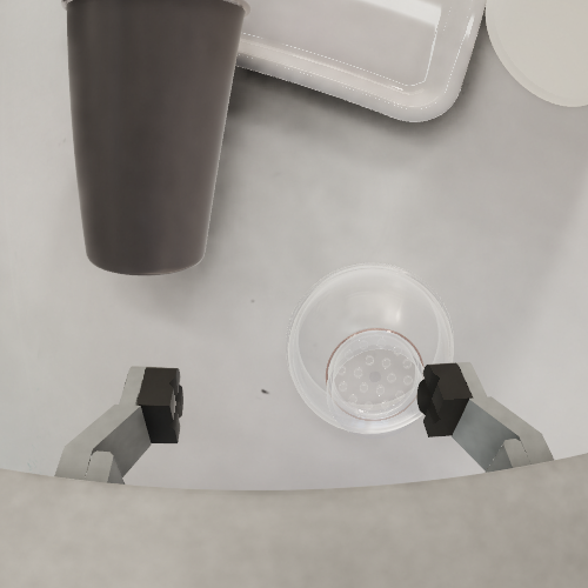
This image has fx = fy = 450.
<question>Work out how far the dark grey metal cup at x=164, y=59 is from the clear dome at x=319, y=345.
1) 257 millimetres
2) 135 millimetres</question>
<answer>2) 135 millimetres</answer>
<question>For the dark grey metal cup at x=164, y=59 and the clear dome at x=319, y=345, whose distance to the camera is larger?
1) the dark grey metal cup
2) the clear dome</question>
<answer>2) the clear dome</answer>
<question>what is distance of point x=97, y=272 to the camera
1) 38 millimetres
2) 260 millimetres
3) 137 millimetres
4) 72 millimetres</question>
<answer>2) 260 millimetres</answer>
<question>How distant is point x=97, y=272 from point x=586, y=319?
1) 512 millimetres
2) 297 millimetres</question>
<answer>2) 297 millimetres</answer>
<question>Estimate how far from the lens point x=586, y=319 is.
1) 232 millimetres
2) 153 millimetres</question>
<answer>1) 232 millimetres</answer>
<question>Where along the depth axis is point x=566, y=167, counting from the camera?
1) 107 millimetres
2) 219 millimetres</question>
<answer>2) 219 millimetres</answer>
